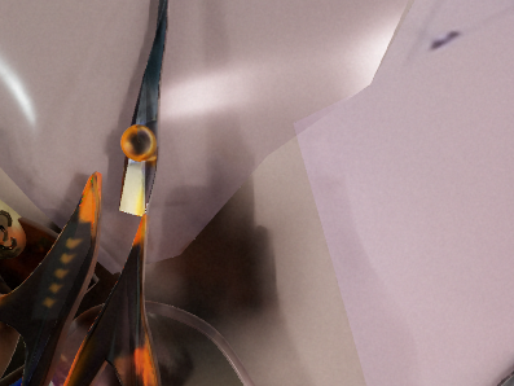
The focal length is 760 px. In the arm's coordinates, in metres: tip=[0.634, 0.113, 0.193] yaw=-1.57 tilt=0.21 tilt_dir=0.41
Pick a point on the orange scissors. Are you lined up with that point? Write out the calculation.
Orange scissors: pixel (108, 334)
Spot straight below the gripper: (229, 150)
Error right in the picture ≈ -0.035 m
Error up in the picture ≈ -0.050 m
Picture right, in the arm's axes = (cos(yaw), sin(yaw)) = (cos(-1.57), sin(-1.57)) = (0.001, -1.000)
Picture up, in the arm's axes = (-sin(yaw), cos(yaw)) = (1.000, 0.001)
Move = error right × picture right + error up × picture up = -0.035 × (0.001, -1.000) + (-0.050) × (1.000, 0.001) = (-0.050, 0.035) m
Goal = tip + move = (0.634, 0.113) + (-0.050, 0.035) = (0.584, 0.148) m
Length of the move = √((-0.050)² + 0.035²) = 0.061 m
Lined up (within 0.02 m)? 0.061 ≥ 0.02, so no
